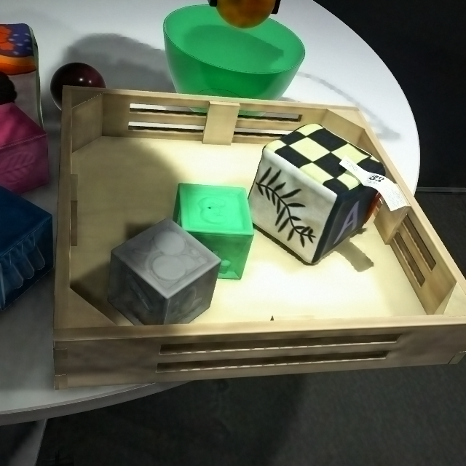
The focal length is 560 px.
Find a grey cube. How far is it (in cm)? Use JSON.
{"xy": [161, 291], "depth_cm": 35.8}
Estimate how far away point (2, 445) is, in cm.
103.5
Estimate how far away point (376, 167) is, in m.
0.460
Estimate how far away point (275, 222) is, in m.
0.477
